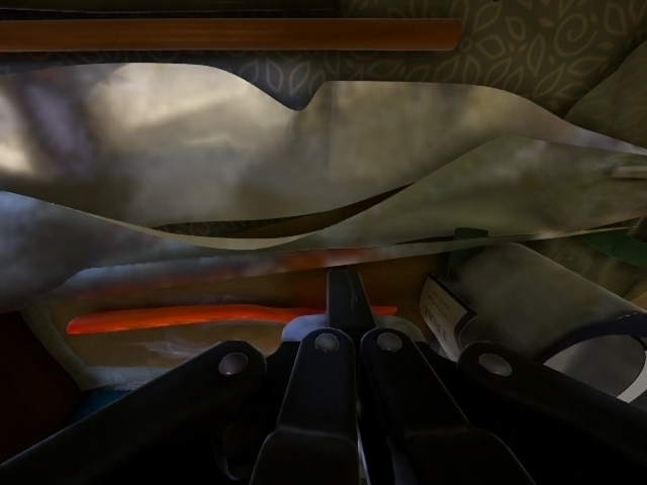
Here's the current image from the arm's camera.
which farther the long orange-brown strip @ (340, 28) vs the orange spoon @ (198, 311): The orange spoon.
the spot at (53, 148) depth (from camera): 0.094 meters.
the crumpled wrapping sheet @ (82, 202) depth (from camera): 0.103 meters.
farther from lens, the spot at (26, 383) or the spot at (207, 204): The spot at (26, 383).
